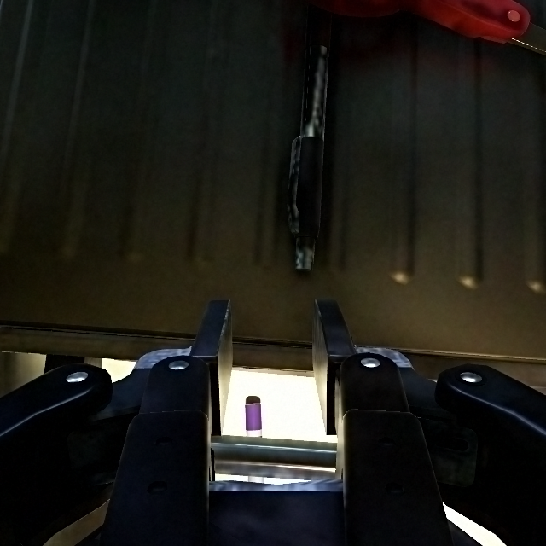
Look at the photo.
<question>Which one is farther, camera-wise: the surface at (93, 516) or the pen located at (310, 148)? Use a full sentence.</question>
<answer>Of the surface at (93, 516) and the pen located at (310, 148), the more remote from the camera is the surface at (93, 516).</answer>
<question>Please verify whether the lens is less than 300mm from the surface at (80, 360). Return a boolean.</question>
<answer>true</answer>
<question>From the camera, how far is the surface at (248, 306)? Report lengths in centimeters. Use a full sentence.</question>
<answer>The depth of the surface at (248, 306) is 19.8cm.</answer>
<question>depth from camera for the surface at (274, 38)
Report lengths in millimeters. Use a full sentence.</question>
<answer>In this image, the depth of the surface at (274, 38) is roughly 219mm.</answer>
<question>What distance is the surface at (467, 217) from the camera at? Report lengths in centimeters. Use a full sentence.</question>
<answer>The surface at (467, 217) lies at roughly 20.3cm from the camera.</answer>
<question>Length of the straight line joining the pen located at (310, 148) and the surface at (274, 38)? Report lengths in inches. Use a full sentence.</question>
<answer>The 3D distance between the pen located at (310, 148) and the surface at (274, 38) comes to 2.4in.</answer>
